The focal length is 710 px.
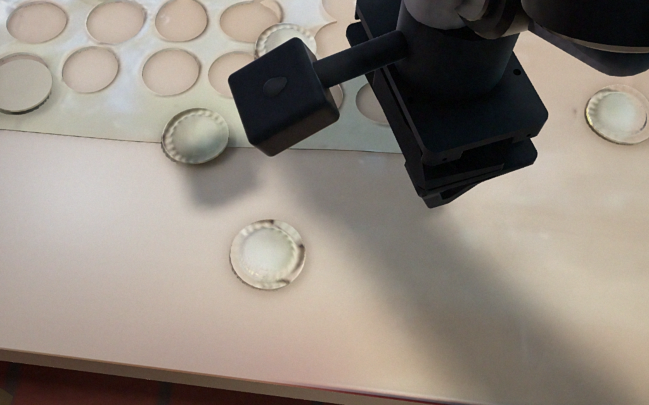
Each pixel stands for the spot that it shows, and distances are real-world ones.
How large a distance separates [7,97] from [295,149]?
20.6 centimetres

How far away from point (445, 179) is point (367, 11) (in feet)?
0.317

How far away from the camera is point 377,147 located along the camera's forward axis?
0.508m

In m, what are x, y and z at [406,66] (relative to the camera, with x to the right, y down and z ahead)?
(0.039, -0.065, 0.340)

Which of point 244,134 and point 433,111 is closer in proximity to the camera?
point 433,111

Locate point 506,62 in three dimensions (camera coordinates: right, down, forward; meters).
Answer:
(0.086, -0.066, 0.335)

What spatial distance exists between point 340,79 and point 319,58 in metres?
0.218

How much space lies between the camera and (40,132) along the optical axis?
0.504 meters

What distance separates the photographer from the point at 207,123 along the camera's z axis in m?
0.499

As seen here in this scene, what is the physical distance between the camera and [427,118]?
339 millimetres

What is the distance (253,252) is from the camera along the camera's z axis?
1.500 feet

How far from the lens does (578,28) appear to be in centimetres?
19.8

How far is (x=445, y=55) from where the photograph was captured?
0.316 m

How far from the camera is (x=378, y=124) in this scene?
20.32 inches

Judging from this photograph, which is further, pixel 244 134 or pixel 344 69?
pixel 244 134

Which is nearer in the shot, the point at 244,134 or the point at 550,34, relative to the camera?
the point at 550,34

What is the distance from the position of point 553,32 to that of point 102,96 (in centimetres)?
38.7
